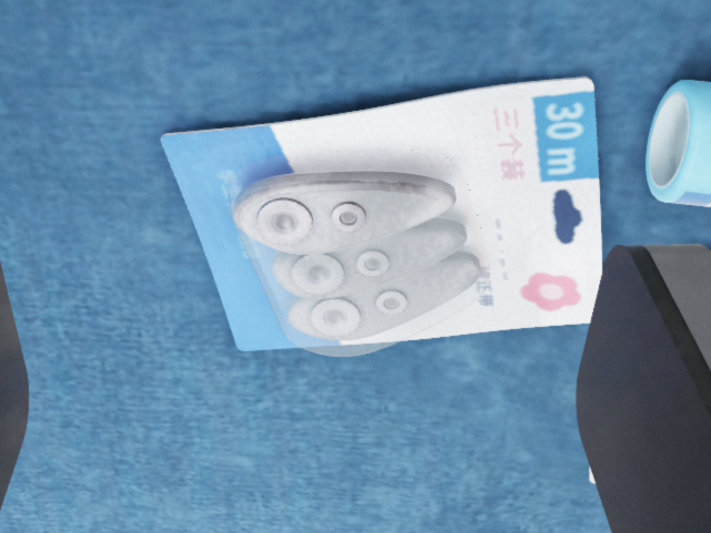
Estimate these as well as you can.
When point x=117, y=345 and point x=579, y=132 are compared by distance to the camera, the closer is point x=579, y=132.
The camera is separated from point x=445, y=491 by 53.1 centimetres.
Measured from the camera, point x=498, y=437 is 50.2 centimetres away.
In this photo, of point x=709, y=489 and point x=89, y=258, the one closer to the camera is point x=709, y=489.
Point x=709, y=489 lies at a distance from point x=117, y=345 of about 42.6 centimetres.
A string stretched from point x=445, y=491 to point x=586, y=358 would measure 45.8 centimetres.
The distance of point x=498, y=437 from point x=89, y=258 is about 23.1 centimetres.
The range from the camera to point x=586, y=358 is 8.9 centimetres.
